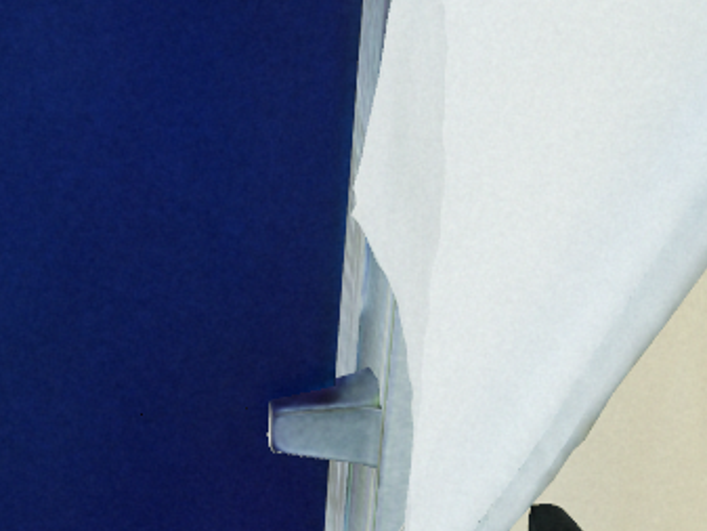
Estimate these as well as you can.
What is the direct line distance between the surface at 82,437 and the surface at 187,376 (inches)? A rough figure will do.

3

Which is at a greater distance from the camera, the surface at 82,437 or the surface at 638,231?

surface at 82,437

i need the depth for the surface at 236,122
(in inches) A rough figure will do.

37

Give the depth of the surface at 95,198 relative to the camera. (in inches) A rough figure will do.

38

